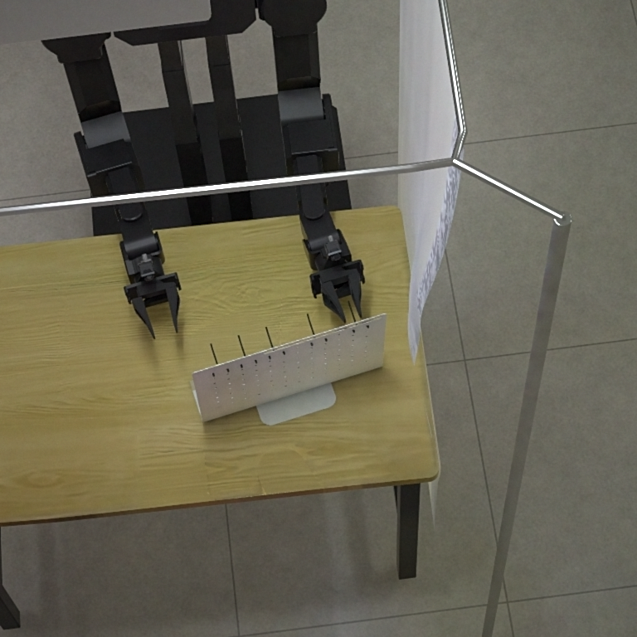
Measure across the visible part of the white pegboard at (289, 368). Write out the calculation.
True size ≈ 36.0 cm
Opposite edges: (195, 398), (384, 339)
Size in pixels = sqrt((384 - 195)^2 + (398 - 339)^2) = 198 px
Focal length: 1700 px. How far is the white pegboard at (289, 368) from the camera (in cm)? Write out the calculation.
Distance = focal length * true size / size in pixels = 1700 * 36.0 / 198 = 309.1 cm
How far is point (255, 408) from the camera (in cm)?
320.8
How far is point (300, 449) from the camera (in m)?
3.166
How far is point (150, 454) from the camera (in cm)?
317.3
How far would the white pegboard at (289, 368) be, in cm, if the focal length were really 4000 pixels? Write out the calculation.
Distance = focal length * true size / size in pixels = 4000 * 36.0 / 198 = 727.3 cm
